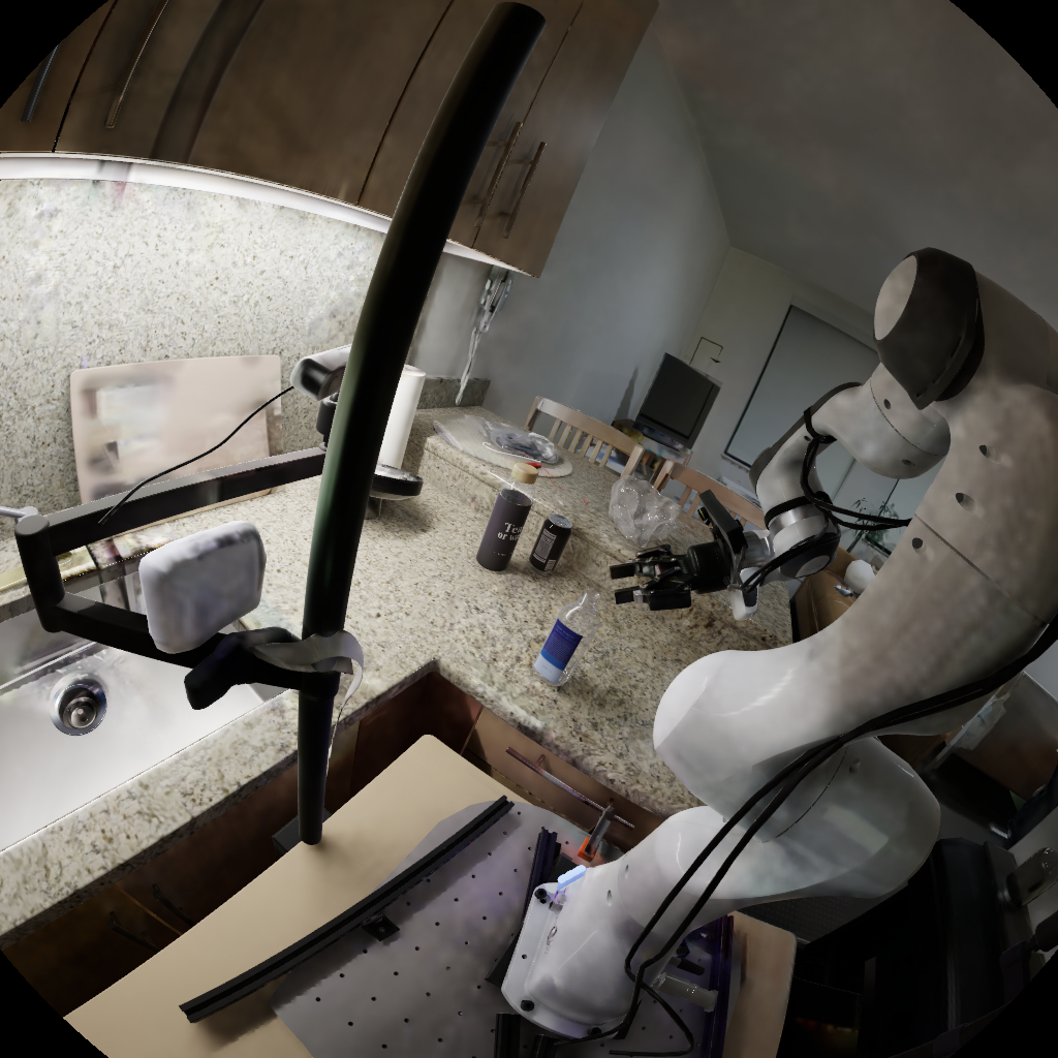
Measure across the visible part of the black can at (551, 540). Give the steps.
Real size ≈ 13.4 cm
Edge pixels: (539, 571), (562, 515)
Apparent size = √((562 - 539)² + (571 - 515)²) = 61 px
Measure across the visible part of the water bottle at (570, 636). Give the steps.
Real size ≈ 6.4 cm
Edge pixels: (552, 626), (587, 646)
Apparent size = √((587 - 552)² + (646 - 626)²) = 40 px
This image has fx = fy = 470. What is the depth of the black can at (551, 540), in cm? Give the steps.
Distance from the camera = focal length · real size / apparent size = 470 · 13.4 / 61 = 103.2 cm
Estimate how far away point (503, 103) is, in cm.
15.0
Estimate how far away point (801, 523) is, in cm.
52.7
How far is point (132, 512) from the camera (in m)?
0.260
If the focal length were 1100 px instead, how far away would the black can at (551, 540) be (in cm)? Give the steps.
Distance from the camera = focal length · real size / apparent size = 1100 · 13.4 / 61 = 241.6 cm
